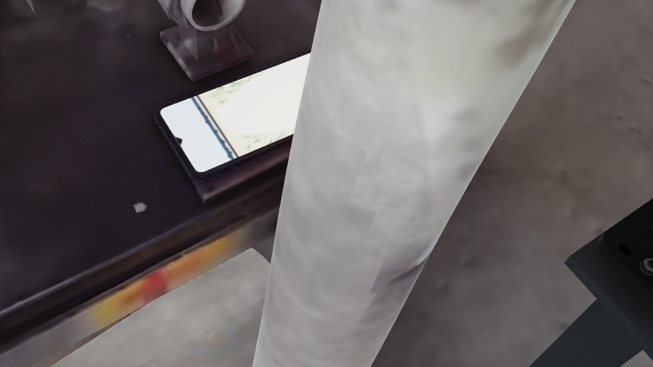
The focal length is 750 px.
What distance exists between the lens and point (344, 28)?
33.0 centimetres

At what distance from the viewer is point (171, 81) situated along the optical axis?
0.623 m

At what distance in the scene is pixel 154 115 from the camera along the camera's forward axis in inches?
23.57

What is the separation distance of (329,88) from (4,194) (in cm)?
30.1

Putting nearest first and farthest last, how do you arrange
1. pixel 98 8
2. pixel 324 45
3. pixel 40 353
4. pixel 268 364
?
pixel 324 45, pixel 40 353, pixel 98 8, pixel 268 364

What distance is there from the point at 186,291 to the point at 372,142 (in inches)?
32.87

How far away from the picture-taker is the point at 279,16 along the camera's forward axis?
0.682 m

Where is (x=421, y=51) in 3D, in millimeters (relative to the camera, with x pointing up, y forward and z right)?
(55, 309, 40)

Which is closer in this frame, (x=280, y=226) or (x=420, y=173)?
(x=420, y=173)

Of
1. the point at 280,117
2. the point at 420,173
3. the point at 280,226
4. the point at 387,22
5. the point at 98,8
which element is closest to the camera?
the point at 387,22

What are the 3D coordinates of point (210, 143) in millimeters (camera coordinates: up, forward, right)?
(32, 583, -90)

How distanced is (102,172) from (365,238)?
9.20 inches

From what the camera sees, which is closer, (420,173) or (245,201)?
(420,173)

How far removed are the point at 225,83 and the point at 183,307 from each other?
58.3cm

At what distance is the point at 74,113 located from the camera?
590 mm

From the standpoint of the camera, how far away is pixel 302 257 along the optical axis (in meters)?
0.497

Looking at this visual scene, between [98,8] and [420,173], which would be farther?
[98,8]

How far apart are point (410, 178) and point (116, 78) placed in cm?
32.7

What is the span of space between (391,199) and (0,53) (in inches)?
15.10

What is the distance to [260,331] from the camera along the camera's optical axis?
2.298ft

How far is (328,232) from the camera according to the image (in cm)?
45.1

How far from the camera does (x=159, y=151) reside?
1.915 feet

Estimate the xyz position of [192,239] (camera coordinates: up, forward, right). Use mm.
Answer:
(-45, 593, -107)
